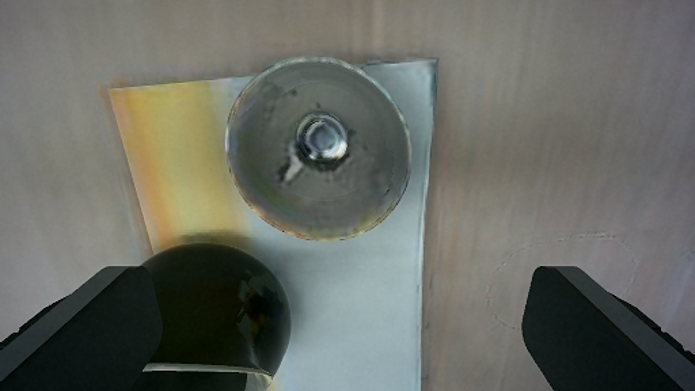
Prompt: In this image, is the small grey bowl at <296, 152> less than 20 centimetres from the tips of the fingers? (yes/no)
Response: Yes.

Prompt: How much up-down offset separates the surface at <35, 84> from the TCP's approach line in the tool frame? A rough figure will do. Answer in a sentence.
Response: Relative to where the jaws point in the wrist view, the surface at <35, 84> is 4 centimetres up.

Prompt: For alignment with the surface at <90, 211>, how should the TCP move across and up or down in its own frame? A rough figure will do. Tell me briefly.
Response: You'd move 14 centimetres left and 2 centimetres down.

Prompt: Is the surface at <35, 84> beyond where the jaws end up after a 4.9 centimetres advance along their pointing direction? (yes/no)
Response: Yes.

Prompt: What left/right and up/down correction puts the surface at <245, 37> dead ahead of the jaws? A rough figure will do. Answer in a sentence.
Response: To center the surface at <245, 37> on the tool axis, the gripper moves 4 centimetres left and 6 centimetres up.

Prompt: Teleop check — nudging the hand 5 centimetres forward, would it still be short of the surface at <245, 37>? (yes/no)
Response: Yes.

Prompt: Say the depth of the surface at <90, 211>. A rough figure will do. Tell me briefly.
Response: The depth of the surface at <90, 211> is 18 centimetres.

